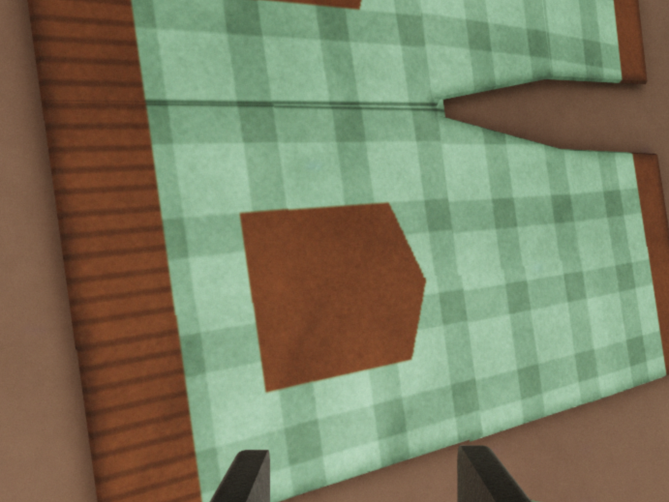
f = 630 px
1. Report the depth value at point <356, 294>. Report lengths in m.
About 0.252 m from the camera.
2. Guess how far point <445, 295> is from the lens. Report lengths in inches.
10.8 in, roughly.
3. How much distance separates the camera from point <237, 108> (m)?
I'd estimate 0.235 m.
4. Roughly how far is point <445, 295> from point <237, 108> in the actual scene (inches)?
Approximately 4.6 in.
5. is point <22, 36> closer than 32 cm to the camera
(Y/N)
Y
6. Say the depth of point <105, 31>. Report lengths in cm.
That's 21.4 cm.
